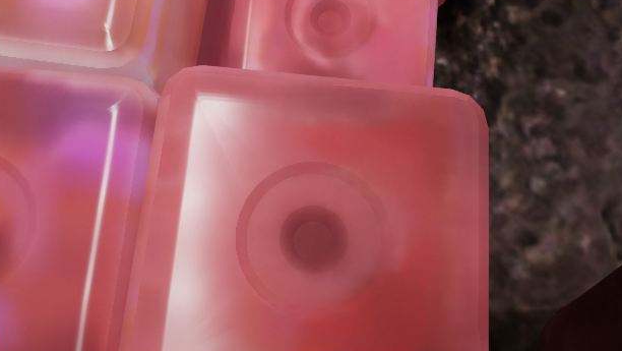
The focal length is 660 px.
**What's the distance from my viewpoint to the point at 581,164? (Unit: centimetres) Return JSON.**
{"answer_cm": 22.1}

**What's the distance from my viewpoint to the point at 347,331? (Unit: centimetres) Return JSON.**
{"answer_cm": 10.0}

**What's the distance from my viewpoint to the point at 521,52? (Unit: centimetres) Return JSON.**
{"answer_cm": 22.9}

